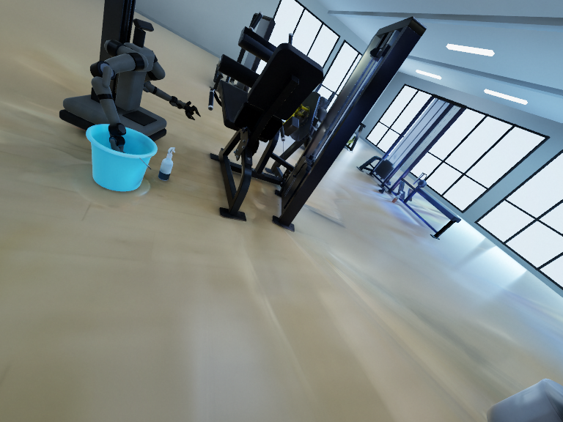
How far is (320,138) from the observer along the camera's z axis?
2008mm

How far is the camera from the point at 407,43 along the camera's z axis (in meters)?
1.252

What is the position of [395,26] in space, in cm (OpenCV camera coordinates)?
(67.3, -108.8, 136.5)

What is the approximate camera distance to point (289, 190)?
199.9 cm

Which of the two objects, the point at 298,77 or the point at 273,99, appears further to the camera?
the point at 273,99

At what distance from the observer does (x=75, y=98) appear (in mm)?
1491

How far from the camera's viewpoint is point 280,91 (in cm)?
135.1

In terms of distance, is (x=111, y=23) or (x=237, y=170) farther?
(x=237, y=170)

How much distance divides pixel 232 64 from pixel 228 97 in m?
0.580

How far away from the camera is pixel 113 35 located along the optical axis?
55.47 inches

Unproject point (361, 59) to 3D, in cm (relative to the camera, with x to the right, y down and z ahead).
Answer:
(58.9, -111.2, 169.8)

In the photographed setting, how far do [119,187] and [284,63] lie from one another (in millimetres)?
1140

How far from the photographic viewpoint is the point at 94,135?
4.089 feet

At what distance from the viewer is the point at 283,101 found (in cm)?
139.4

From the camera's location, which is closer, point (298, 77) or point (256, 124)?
point (298, 77)

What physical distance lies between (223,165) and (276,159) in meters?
0.496

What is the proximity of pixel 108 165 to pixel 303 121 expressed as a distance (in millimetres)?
1715

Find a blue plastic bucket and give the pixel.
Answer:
[112,176]

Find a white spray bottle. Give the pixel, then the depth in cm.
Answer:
(168, 164), 154.5 cm
